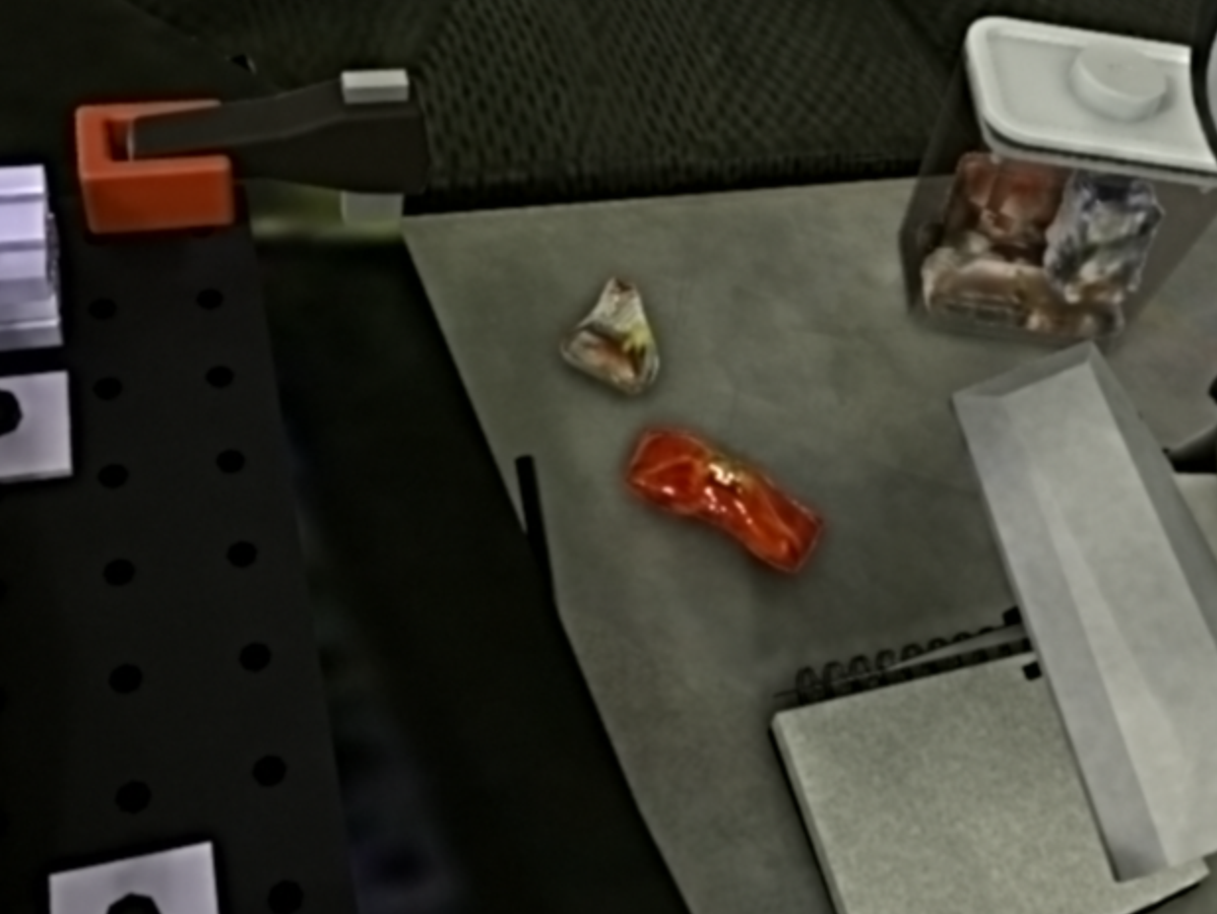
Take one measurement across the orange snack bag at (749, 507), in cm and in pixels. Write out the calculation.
Physical span ≈ 10.4 cm
Edge pixels: (638, 450), (815, 541)
Span in pixels = √((815 - 638)² + (541 - 450)²) = 199 px
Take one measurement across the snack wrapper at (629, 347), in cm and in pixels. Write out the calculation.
Physical span ≈ 4.8 cm
Edge pixels: (590, 315), (655, 369)
Span in pixels = √((655 - 590)² + (369 - 315)²) = 85 px
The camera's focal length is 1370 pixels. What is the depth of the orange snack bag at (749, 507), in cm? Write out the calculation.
Distance = focal length × physical span / span in pixels = 1370 × 10.4 / 199 = 71.6 cm
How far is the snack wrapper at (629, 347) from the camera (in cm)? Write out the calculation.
Distance = focal length × physical span / span in pixels = 1370 × 4.8 / 85 = 77.4 cm
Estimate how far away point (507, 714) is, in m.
0.301
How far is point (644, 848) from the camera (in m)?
0.287
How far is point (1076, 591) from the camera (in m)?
0.355
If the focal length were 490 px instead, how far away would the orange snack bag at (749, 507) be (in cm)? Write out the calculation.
Distance = focal length × physical span / span in pixels = 490 × 10.4 / 199 = 25.6 cm
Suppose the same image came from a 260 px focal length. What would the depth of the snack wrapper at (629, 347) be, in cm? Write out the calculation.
Distance = focal length × physical span / span in pixels = 260 × 4.8 / 85 = 14.7 cm
